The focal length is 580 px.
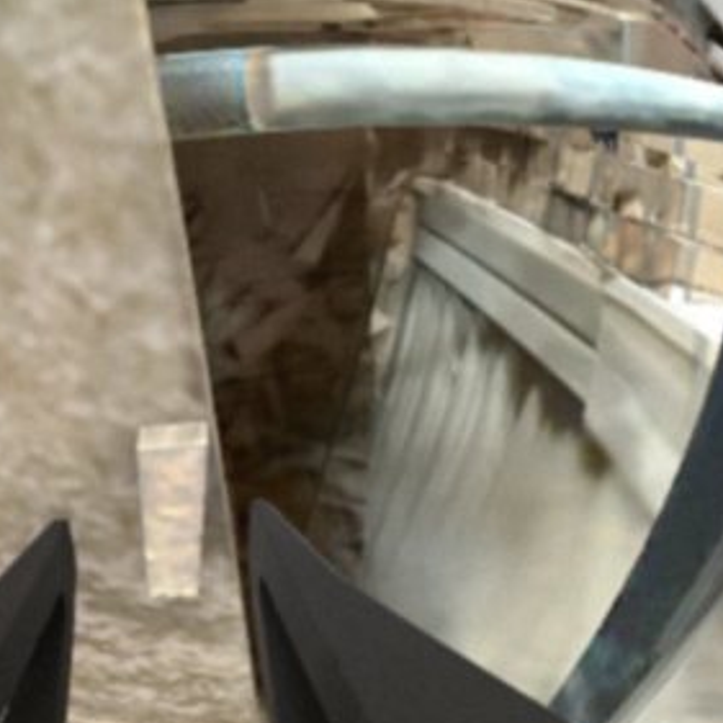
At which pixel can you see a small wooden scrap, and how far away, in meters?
(171, 505), 0.104 meters

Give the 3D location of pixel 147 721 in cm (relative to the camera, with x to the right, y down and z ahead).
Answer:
(-6.1, 12.1, 15.5)

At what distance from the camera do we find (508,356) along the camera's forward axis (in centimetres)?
70.5

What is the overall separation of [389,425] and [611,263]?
0.48 metres

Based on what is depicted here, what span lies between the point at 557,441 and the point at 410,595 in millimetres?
379

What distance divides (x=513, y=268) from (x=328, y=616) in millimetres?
687

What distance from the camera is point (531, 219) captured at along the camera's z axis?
752 mm

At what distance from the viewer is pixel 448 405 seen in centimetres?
81.9

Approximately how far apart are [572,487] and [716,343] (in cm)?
21.3

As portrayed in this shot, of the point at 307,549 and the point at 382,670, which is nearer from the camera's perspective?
the point at 382,670

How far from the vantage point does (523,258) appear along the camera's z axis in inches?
27.52

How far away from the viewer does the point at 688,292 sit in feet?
1.78

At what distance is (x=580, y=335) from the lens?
59.3 cm

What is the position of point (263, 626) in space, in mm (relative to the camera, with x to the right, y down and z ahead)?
(-15, 48, 95)

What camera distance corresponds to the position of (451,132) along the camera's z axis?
2.947ft

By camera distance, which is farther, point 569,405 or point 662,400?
point 569,405

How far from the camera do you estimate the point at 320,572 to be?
0.08 meters

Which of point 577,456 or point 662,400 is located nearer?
point 662,400
